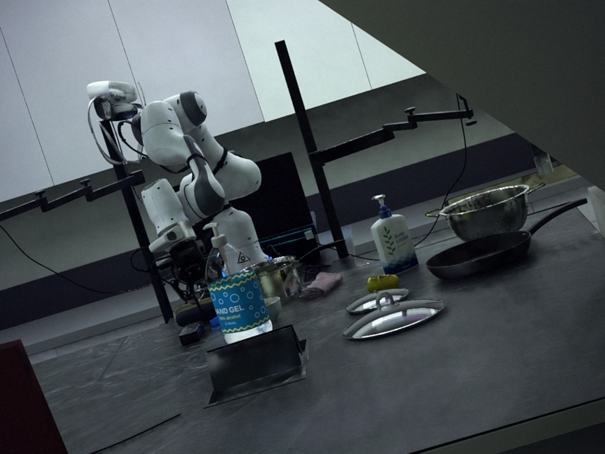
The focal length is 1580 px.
Which object, the point at (358, 418) or the black eraser at (188, 336), has more distance to the camera?

The black eraser at (188, 336)

Can you tell if the white pump bottle at (398, 256) is more than 3 metres away from the camera? Return a boolean.

True

Is the point at (526, 339) located more distant from the camera compared to the point at (303, 237)? Return a boolean.

False

